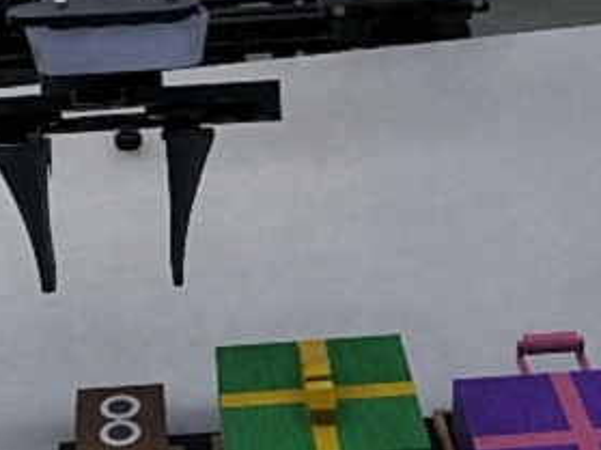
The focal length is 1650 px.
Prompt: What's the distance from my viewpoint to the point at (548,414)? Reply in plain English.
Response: From the lens, the point at (548,414) is about 803 millimeters away.

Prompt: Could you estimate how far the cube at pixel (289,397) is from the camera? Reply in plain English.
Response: The camera sees the cube at pixel (289,397) at a depth of 763 millimeters.

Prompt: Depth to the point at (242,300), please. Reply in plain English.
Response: Relative to the camera, the point at (242,300) sits at a depth of 960 millimeters.

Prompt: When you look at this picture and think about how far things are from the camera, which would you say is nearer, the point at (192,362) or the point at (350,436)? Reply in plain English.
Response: Of the point at (192,362) and the point at (350,436), the one in front from the camera's view is the point at (350,436).

